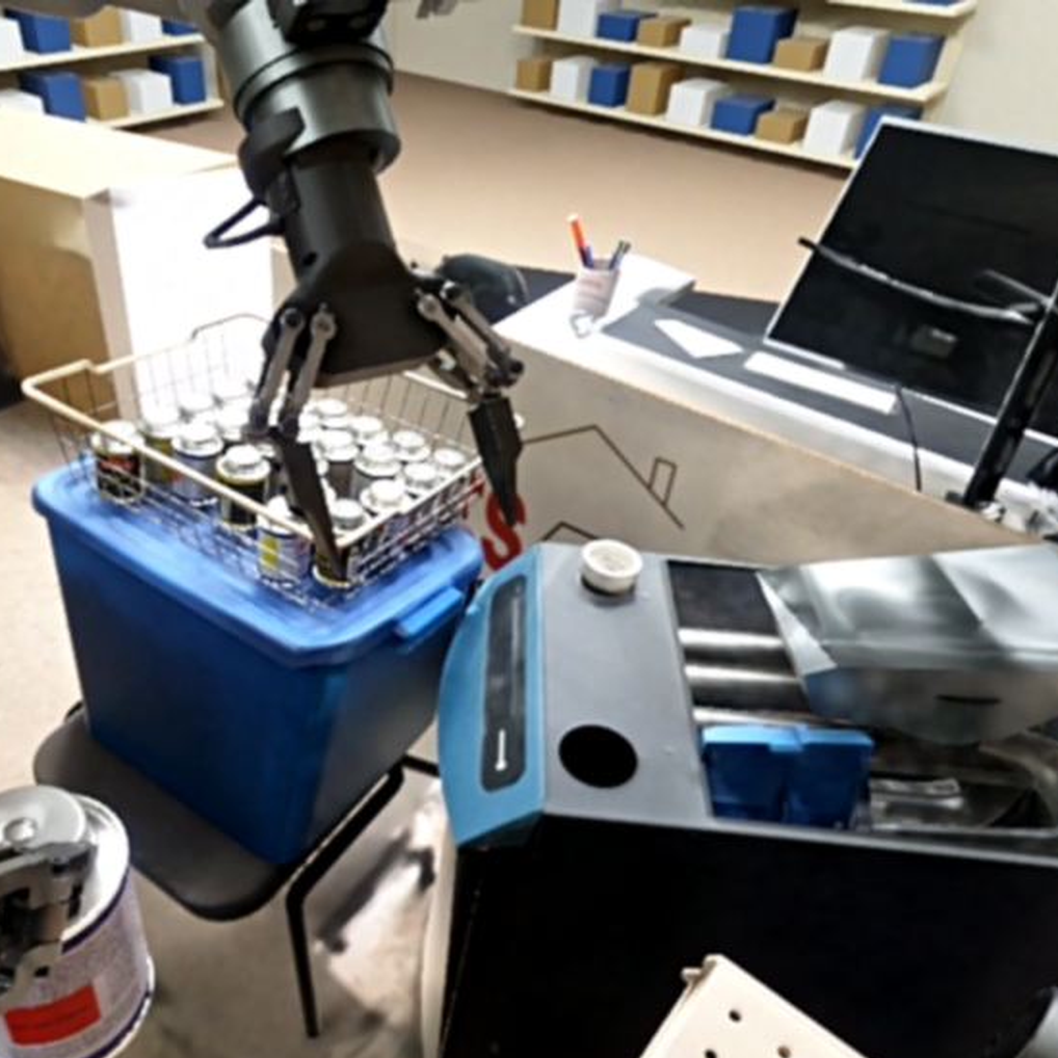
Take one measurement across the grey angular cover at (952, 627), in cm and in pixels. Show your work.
True size: about 22.9 cm
Opposite edges: (946, 553), (963, 745)
Size in the image = sqrt((963 - 946)^2 + (745 - 553)^2) = 193 px
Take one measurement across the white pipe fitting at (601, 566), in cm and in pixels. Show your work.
True size: about 7.5 cm
Opposite edges: (580, 560), (635, 578)
Size in the image = sqrt((635 - 580)^2 + (578 - 560)^2) = 58 px
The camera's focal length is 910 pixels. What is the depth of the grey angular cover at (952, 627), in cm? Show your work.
Distance from the camera = focal length * true size / size in the image = 910 * 22.9 / 193 = 108.0 cm
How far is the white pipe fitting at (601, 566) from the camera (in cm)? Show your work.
Distance from the camera = focal length * true size / size in the image = 910 * 7.5 / 58 = 117.7 cm
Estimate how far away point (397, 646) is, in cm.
111.0
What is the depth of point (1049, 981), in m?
1.045
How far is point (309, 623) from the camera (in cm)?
112.3
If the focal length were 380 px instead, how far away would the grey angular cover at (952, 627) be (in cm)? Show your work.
Distance from the camera = focal length * true size / size in the image = 380 * 22.9 / 193 = 45.1 cm
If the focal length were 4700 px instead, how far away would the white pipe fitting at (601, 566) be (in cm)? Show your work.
Distance from the camera = focal length * true size / size in the image = 4700 * 7.5 / 58 = 607.8 cm
